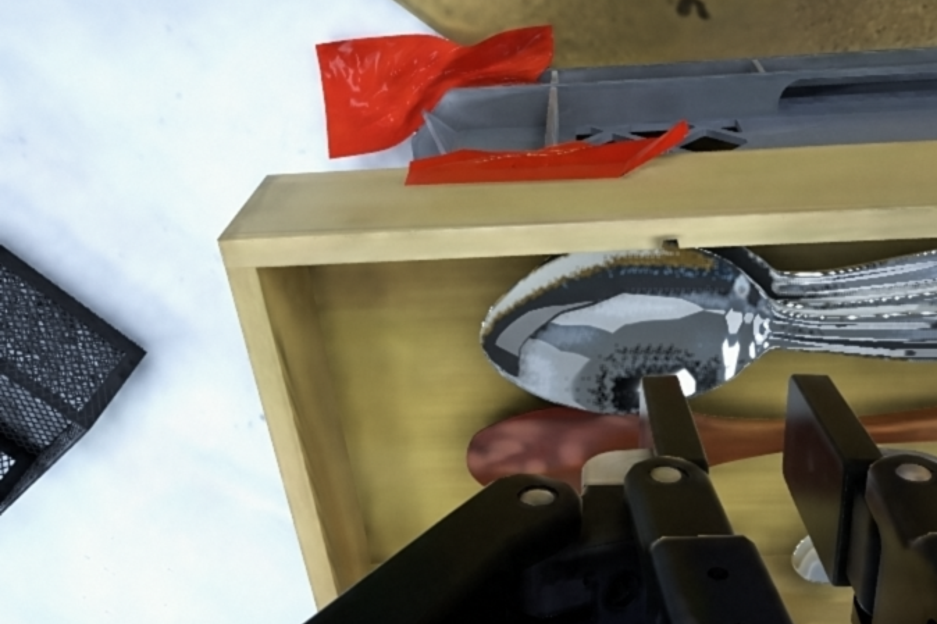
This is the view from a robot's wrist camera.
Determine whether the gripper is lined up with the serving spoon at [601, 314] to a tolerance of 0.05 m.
Yes.

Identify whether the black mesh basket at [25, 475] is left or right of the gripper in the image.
left

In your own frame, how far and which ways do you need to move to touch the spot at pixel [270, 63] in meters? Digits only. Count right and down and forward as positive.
-0.149, -0.057, 0.194

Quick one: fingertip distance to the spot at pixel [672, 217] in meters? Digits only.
0.058

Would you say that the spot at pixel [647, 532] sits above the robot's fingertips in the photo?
No.

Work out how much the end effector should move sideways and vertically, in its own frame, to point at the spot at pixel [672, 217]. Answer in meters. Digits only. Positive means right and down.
-0.007, -0.029

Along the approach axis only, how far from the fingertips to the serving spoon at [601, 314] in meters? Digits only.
0.082

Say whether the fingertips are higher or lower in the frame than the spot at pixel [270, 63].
Lower.

